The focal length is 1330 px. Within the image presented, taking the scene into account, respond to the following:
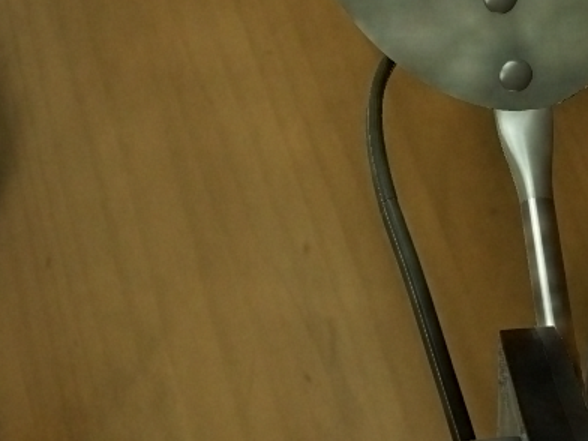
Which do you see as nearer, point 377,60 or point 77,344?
point 77,344

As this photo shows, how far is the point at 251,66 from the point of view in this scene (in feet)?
0.962

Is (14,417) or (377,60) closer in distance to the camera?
(14,417)

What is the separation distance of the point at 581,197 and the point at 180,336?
0.088 meters

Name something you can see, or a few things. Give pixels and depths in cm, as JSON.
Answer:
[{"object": "black power cord", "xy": [398, 227], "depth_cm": 23.2}]

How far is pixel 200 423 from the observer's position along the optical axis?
10.26 inches

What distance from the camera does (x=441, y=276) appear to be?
10.70 inches

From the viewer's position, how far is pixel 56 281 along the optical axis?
0.274 meters

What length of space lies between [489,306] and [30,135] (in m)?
0.104

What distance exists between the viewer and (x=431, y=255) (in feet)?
0.898

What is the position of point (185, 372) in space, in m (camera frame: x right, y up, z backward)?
(-0.022, -0.030, -0.265)

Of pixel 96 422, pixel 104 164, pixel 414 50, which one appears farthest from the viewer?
pixel 104 164

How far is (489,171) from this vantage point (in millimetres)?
281

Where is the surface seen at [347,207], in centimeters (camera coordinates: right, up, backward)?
(1.1, 0.3, -27.9)

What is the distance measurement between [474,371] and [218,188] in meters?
0.066

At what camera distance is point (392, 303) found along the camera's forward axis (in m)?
0.270

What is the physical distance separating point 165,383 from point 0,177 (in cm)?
5.9

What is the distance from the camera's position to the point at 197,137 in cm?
28.6
